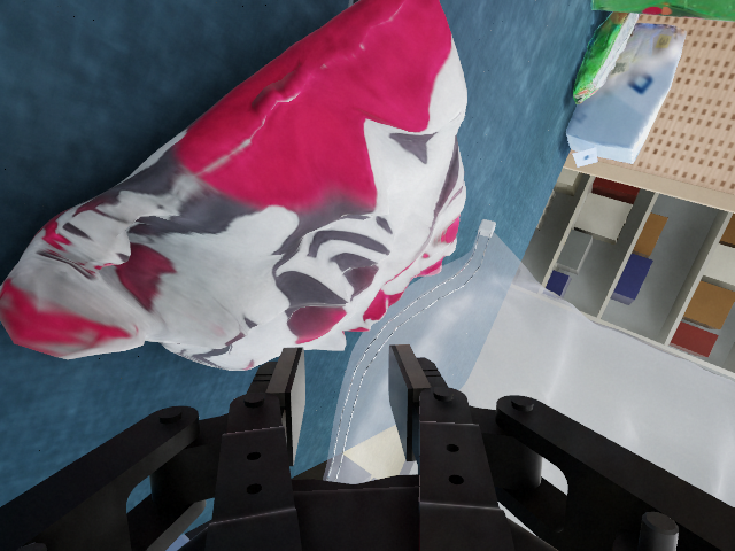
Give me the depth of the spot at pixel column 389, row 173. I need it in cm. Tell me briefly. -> Estimated at 19.0 cm.
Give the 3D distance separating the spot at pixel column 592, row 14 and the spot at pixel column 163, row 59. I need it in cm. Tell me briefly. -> About 66.6 cm.
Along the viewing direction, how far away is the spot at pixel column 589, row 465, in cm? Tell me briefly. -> Maybe 8.5 cm.
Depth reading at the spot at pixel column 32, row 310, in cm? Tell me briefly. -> Looks like 13.1 cm.
